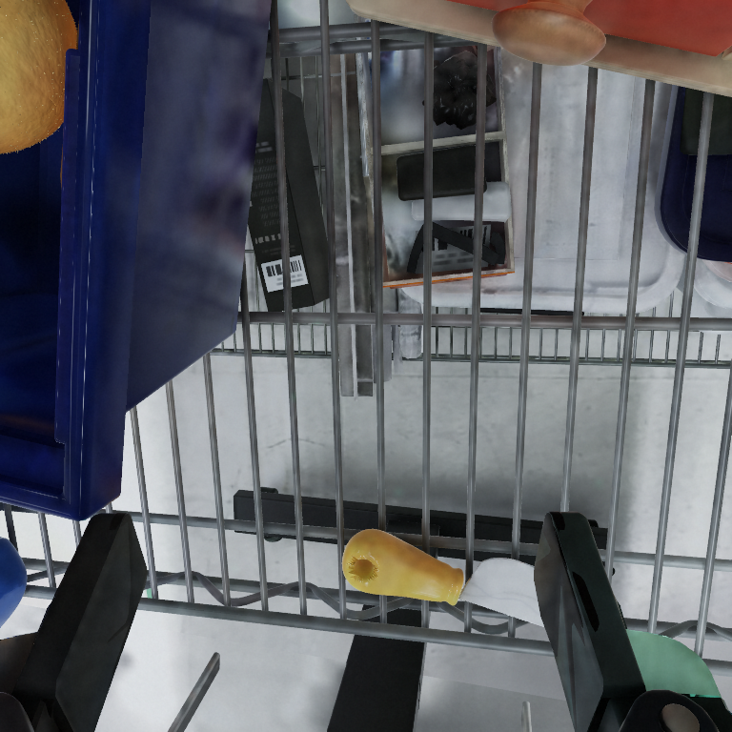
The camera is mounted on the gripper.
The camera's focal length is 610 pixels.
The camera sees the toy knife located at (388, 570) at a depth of 26.7 cm.
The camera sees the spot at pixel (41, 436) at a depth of 15.0 cm.
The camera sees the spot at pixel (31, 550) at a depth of 125.7 cm.
